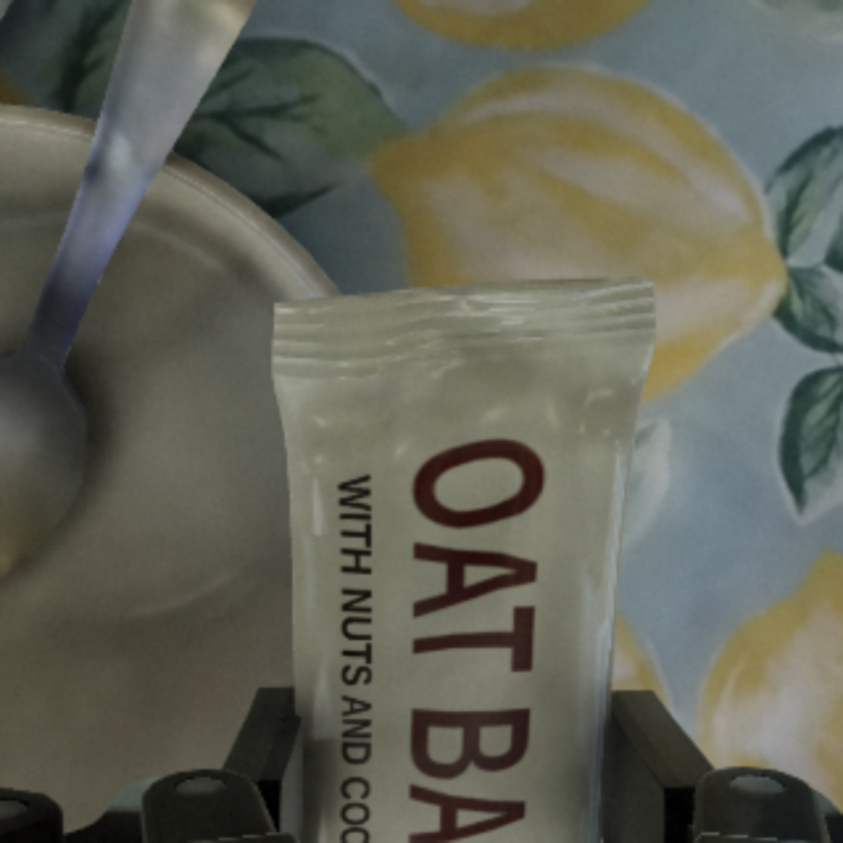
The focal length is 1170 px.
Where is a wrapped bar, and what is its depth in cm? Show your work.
Position in the image: (438, 728)
Edge pixels: (293, 559), (621, 559)
Size in the image = 621 − 293 = 328 px
True size ≈ 3.9 cm
Depth = focal length × true size / size in the image = 1170 × 3.9 / 328 = 13.9 cm
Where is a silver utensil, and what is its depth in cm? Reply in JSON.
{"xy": [9, 486], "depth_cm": 26.8}
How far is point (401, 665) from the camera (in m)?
0.139
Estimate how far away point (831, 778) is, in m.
0.296
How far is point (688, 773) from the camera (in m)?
0.128
